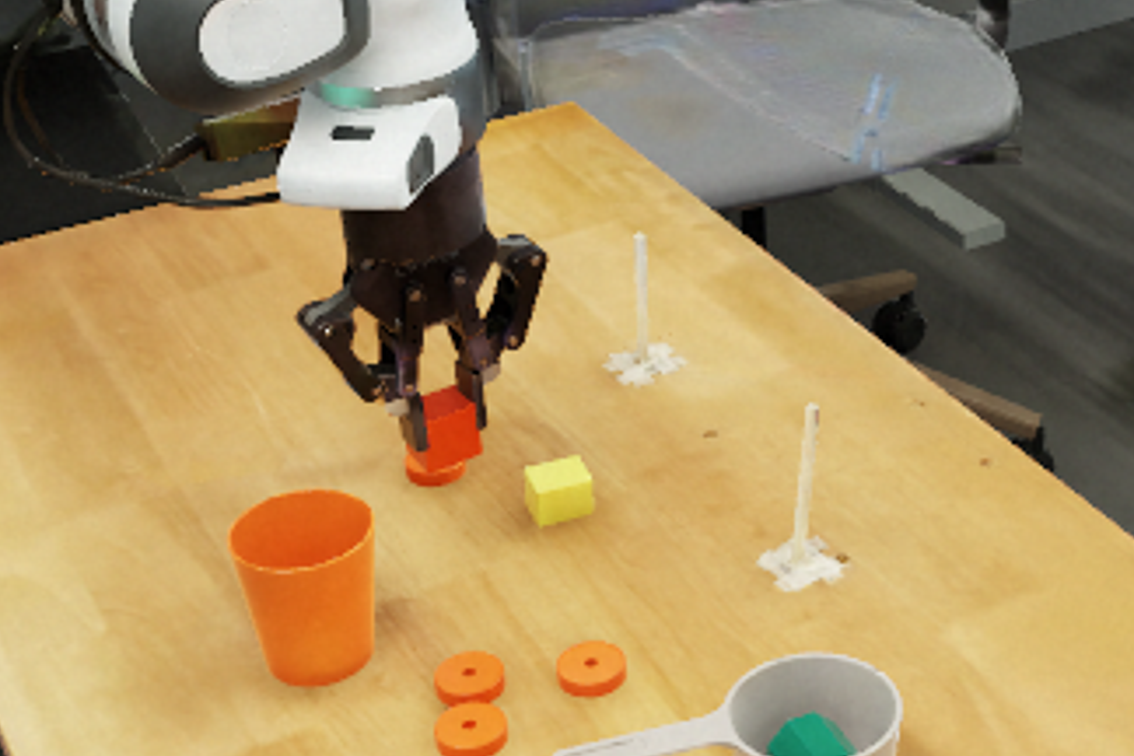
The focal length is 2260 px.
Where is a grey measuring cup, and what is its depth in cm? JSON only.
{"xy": [785, 694], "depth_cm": 113.3}
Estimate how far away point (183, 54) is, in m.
1.021
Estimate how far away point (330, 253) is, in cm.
165.8
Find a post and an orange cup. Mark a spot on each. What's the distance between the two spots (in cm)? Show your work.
Post: pixel (792, 568), depth ≈ 128.9 cm
Orange cup: pixel (320, 610), depth ≈ 117.8 cm
Gap across the image ≈ 24.3 cm
Depth gap = 128.9 − 117.8 = 11.1 cm
Straight-line distance = √(gap across the image² + depth gap²) = √(24.3² + 11.1²) = 26.7 cm
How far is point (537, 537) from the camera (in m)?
1.329
